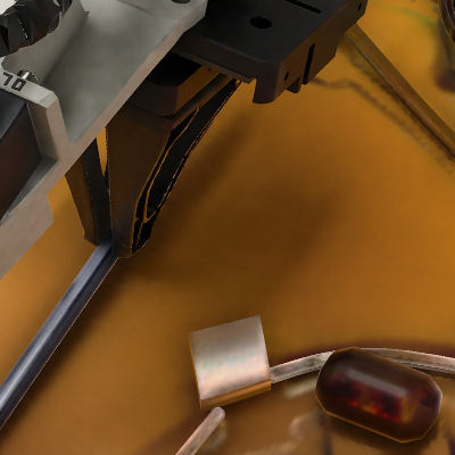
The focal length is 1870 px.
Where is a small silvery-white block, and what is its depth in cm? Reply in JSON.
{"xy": [225, 371], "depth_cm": 53.0}
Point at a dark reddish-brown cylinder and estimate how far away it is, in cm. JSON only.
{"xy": [377, 379], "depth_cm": 51.4}
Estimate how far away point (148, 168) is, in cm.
50.7
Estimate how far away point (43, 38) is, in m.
0.452
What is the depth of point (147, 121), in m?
0.491
